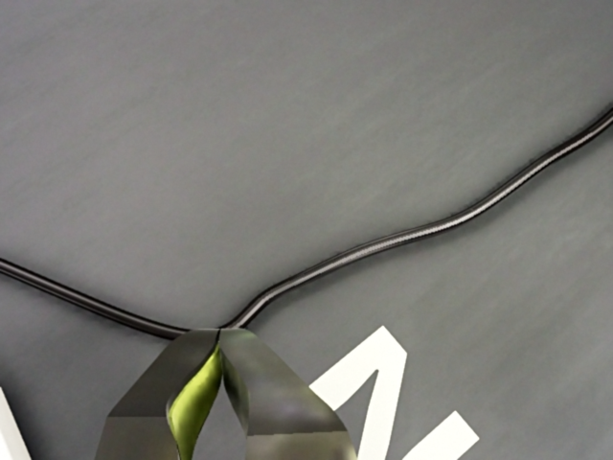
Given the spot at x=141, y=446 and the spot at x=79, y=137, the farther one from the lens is the spot at x=79, y=137.
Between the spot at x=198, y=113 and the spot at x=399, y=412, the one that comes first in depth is the spot at x=399, y=412.
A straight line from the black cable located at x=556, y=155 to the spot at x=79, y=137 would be 15.8 cm long.
